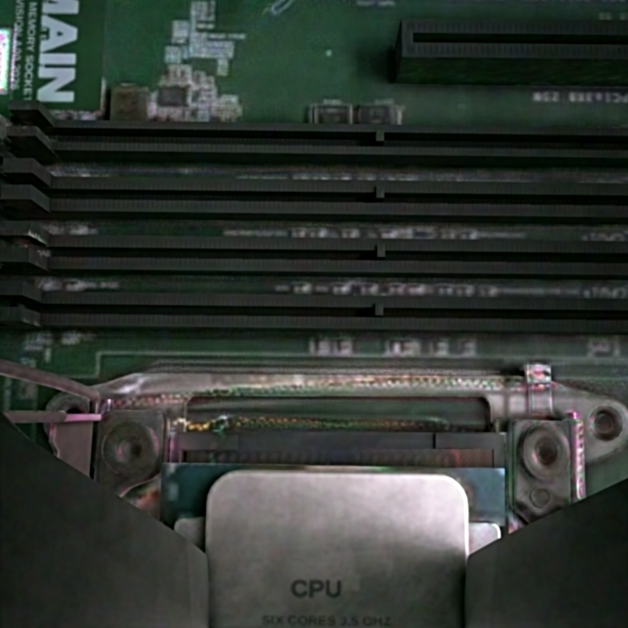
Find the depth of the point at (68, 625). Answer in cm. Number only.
5.2
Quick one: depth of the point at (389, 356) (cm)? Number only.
13.3
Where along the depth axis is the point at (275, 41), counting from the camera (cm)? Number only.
14.1
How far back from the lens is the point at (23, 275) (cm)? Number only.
13.5
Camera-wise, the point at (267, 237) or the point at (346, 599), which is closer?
point at (346, 599)
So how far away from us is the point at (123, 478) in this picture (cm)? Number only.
12.4
